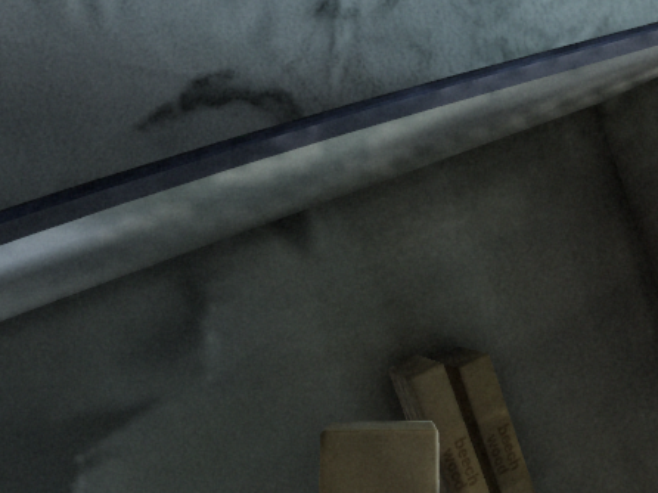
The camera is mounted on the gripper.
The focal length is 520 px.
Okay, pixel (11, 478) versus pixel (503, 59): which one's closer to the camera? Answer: pixel (11, 478)
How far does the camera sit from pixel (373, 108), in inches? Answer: 3.6
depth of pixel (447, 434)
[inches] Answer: 7.2
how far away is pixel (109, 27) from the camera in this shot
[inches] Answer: 7.7
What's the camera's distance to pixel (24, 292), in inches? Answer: 5.7
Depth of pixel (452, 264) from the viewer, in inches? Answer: 8.5
